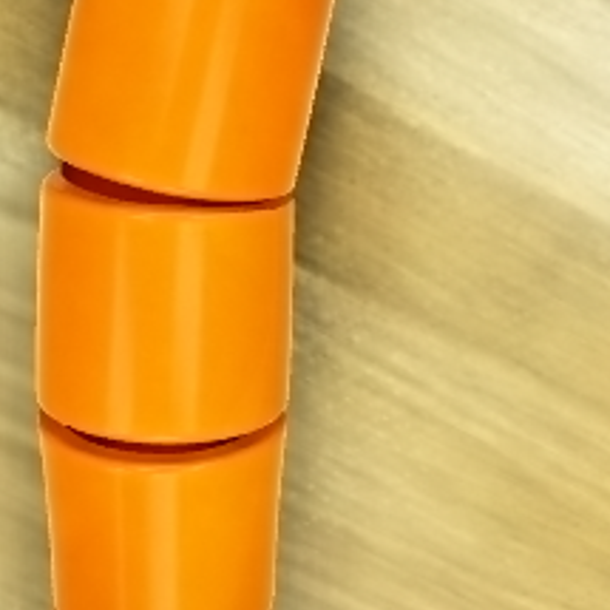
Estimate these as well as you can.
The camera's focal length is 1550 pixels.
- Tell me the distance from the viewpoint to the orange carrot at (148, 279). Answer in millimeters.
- 194 mm
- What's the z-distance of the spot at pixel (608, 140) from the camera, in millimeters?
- 227 mm
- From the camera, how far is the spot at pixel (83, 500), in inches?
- 8.2 in
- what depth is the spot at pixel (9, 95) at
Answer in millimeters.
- 220 mm
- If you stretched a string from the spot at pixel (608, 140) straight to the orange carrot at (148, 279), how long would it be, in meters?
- 0.074 m
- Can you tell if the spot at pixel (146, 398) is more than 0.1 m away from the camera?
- Yes
